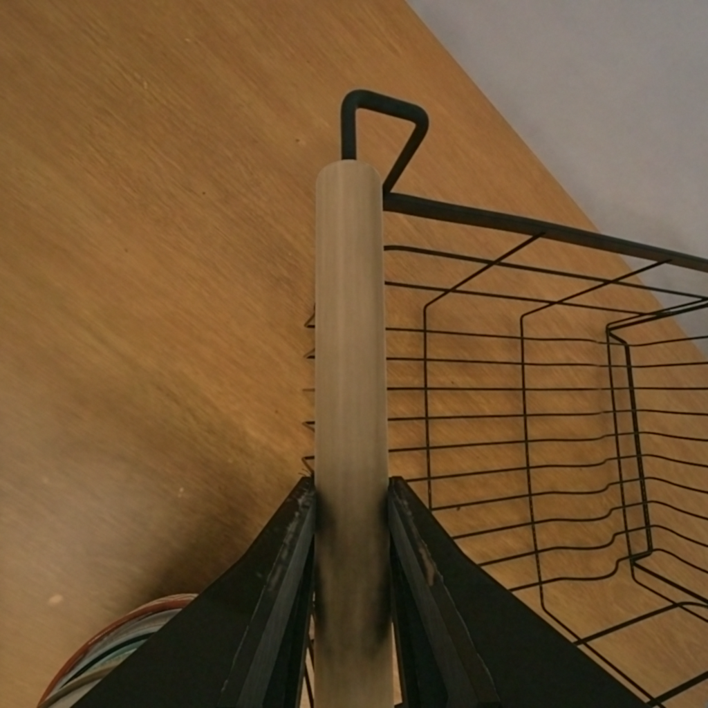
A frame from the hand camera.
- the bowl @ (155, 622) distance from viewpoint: 17.1 cm.
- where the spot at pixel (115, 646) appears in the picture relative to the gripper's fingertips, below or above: Below.
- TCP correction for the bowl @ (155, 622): Left 10.7 cm / down 13.0 cm.
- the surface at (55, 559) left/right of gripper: Left.
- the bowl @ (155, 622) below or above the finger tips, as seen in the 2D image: Below.
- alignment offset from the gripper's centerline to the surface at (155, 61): Left 16.4 cm / up 20.1 cm.
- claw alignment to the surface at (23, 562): Left 21.2 cm / down 13.1 cm.
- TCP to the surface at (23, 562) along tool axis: 7.3 cm.
